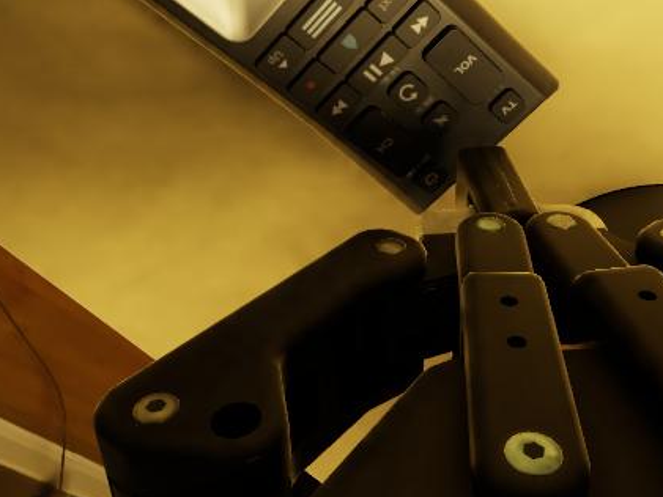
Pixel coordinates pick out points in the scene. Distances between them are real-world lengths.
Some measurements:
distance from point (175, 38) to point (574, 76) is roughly 11 cm
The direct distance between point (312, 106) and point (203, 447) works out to 10 cm.
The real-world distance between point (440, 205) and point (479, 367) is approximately 15 cm.
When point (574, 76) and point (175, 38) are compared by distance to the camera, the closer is point (175, 38).
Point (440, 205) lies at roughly 23 cm from the camera.
